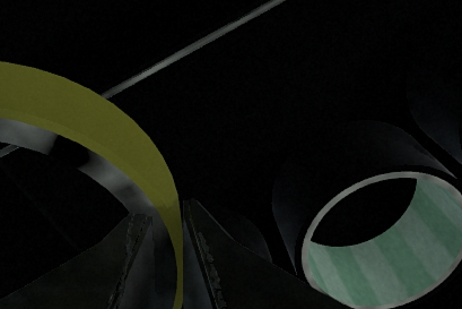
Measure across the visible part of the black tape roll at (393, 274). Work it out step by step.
Physical size ≈ 9.8 cm
Opposite edges: (294, 150), (442, 288)
Size in pixels = sqrt((442 - 294)^2 + (288 - 150)^2) = 202 px
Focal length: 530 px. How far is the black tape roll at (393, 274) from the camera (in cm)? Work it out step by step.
Depth = focal length * physical size / size in pixels = 530 * 9.8 / 202 = 25.7 cm
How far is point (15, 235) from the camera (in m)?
0.260
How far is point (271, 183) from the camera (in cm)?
28.6
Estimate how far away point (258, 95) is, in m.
0.263
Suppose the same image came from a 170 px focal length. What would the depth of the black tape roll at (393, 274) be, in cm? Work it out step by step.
Depth = focal length * physical size / size in pixels = 170 * 9.8 / 202 = 8.2 cm
